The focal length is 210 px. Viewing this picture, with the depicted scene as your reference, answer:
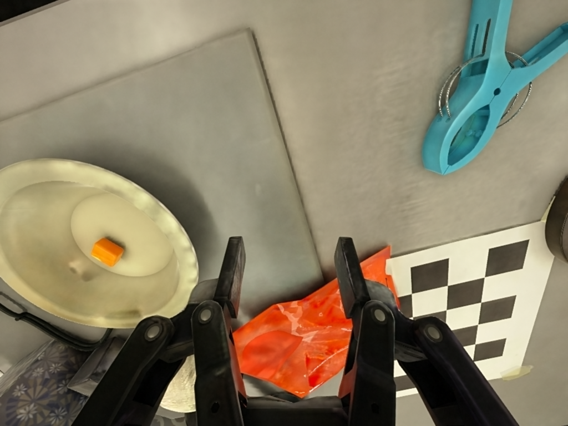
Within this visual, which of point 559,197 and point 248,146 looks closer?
point 248,146

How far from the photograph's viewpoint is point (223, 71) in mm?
148

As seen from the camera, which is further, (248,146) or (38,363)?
(38,363)

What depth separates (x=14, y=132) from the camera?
15.8 cm

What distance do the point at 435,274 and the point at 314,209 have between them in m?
0.16

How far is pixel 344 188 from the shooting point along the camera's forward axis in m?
0.19

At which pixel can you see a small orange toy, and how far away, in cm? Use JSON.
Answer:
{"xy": [108, 253], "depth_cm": 18.9}

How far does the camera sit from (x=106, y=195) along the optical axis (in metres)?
0.18

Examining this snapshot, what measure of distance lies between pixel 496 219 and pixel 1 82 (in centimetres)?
42.8

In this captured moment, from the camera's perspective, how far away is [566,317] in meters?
0.28

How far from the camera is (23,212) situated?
6.23 inches

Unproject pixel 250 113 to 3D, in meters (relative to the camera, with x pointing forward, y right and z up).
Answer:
(0.159, -0.025, 0.074)

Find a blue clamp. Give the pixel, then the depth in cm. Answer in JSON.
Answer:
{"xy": [476, 95], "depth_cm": 14.4}

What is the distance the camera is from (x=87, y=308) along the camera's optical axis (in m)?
0.19

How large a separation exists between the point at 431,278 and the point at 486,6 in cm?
23.0

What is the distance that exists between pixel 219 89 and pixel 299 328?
0.787ft

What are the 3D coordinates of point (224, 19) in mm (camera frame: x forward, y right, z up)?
(141, -39, 128)

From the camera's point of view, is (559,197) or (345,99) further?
(559,197)

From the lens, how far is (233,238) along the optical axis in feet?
0.38

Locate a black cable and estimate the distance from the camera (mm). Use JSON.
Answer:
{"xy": [29, 319], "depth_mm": 232}
